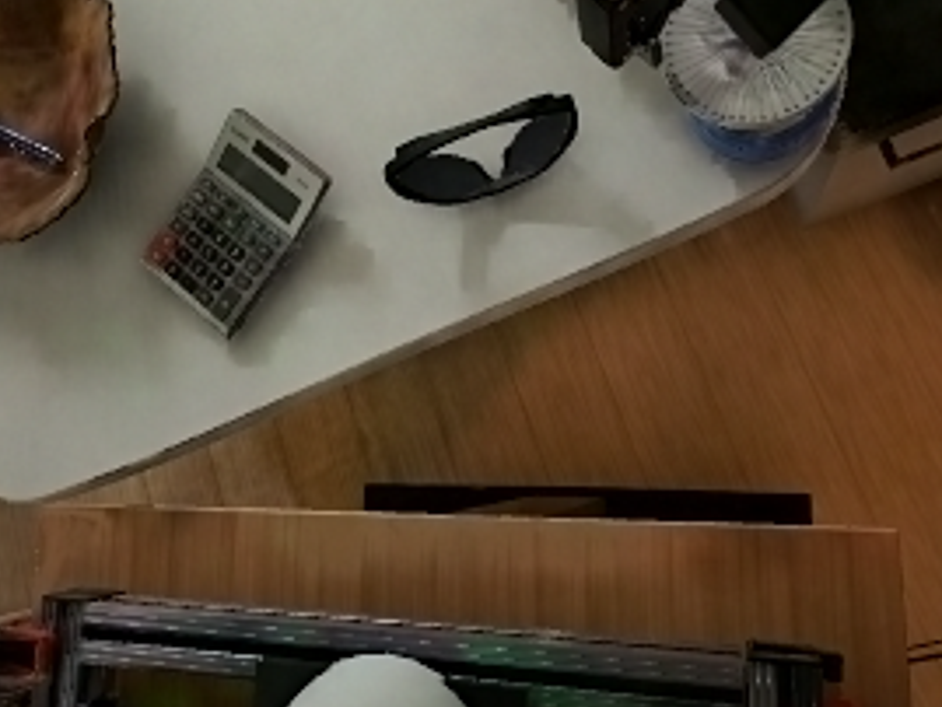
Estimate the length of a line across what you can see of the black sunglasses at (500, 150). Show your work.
True span: about 13.4 cm
Edge pixels: (389, 188), (577, 124)
Span in the image = sqrt((577 - 389)^2 + (188 - 124)^2) = 199 px
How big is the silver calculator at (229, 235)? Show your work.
True span: about 14.3 cm
Edge pixels: (188, 303), (286, 143)
Span in the image = sqrt((286 - 188)^2 + (303 - 143)^2) = 188 px
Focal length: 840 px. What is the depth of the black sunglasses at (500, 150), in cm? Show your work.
Depth = focal length * true span / span in the image = 840 * 13.4 / 199 = 56.6 cm
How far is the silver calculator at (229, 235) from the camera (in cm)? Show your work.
Depth = focal length * true span / span in the image = 840 * 14.3 / 188 = 63.9 cm
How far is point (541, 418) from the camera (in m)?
1.291
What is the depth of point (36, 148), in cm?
67.9
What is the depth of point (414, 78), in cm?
63.0
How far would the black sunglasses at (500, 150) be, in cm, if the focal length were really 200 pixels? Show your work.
Depth = focal length * true span / span in the image = 200 * 13.4 / 199 = 13.5 cm
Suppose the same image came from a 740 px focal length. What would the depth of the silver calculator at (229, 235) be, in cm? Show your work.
Depth = focal length * true span / span in the image = 740 * 14.3 / 188 = 56.3 cm
